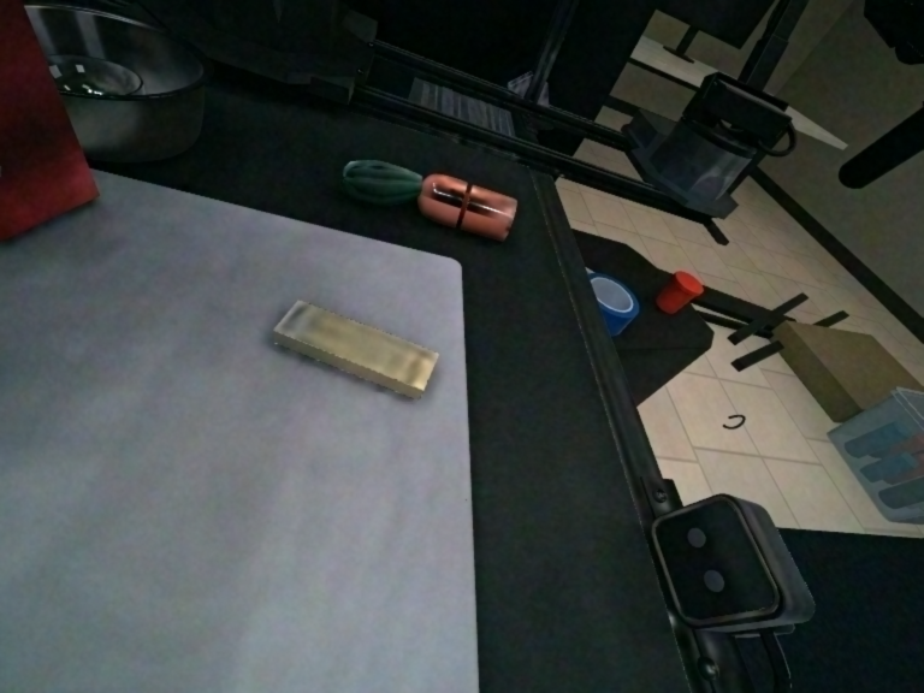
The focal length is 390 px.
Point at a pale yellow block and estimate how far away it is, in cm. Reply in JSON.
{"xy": [353, 344], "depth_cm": 19.7}
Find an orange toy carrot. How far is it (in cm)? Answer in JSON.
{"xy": [445, 208], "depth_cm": 30.2}
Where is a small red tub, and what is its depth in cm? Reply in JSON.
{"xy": [691, 288], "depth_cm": 69.5}
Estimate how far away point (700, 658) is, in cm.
17.2
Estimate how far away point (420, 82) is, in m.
0.525
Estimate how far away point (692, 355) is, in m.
0.728
